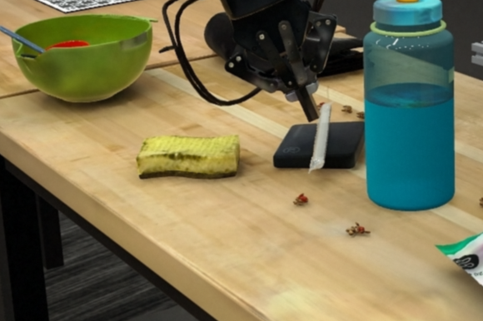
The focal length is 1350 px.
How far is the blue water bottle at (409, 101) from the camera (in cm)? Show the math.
Physical size ≈ 19.0 cm
Edges: (408, 25), (411, 211)
Apparent size = √((411 - 408)² + (211 - 25)²) = 186 px
Distance from the camera = focal length × physical size / apparent size = 1350 × 19.0 / 186 = 137.9 cm
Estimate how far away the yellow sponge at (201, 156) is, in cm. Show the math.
Physical size ≈ 11.5 cm
Edges: (135, 158), (239, 156)
Apparent size = √((239 - 135)² + (158 - 156)²) = 104 px
Distance from the camera = focal length × physical size / apparent size = 1350 × 11.5 / 104 = 149.3 cm
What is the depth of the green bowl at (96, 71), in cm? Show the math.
Physical size ≈ 17.4 cm
Edges: (15, 57), (148, 57)
Apparent size = 148 - 15 = 133 px
Distance from the camera = focal length × physical size / apparent size = 1350 × 17.4 / 133 = 176.6 cm
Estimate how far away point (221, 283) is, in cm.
123.4
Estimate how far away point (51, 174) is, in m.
1.570
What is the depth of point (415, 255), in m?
1.273
